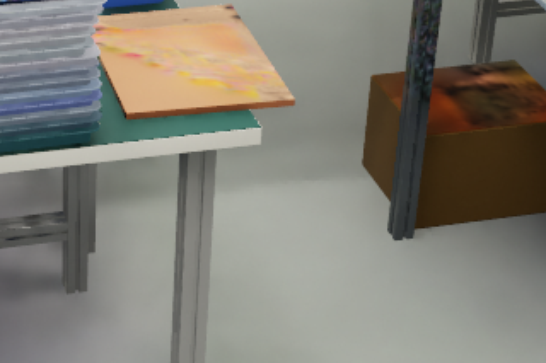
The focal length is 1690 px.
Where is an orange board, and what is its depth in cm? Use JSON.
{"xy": [144, 51], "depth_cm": 232.0}
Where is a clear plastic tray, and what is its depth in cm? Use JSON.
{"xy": [52, 116], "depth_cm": 208.5}
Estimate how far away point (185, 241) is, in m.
2.312
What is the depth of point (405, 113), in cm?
324.2
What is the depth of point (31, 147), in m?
2.099
